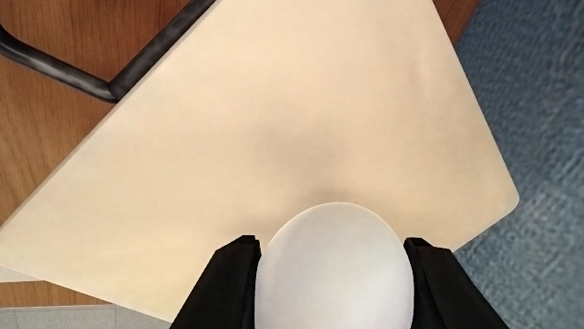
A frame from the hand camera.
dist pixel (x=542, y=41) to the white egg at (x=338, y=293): 0.18 metres
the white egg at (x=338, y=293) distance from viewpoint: 0.06 metres
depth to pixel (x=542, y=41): 0.16 metres
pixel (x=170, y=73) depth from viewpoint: 0.08 metres
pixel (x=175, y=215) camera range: 0.10 metres
